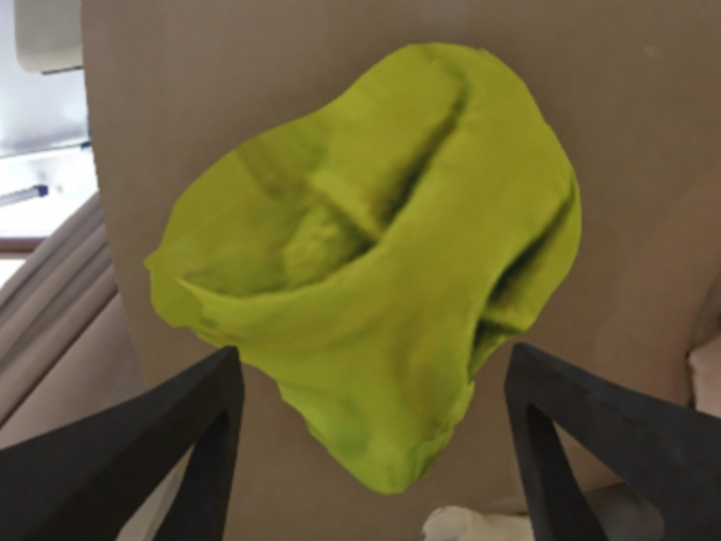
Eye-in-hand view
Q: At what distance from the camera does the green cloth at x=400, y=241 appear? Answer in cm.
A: It's roughly 11.9 cm from the lens.
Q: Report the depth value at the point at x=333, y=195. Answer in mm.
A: Roughly 108 mm.
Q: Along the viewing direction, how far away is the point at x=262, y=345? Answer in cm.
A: Somewhere near 12.2 cm.
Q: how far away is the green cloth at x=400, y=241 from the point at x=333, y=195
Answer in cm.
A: Around 2.2 cm, point to point.
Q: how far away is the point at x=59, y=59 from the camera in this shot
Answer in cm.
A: Estimated at 65.7 cm.
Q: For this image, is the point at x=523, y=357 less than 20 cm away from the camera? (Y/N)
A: Y
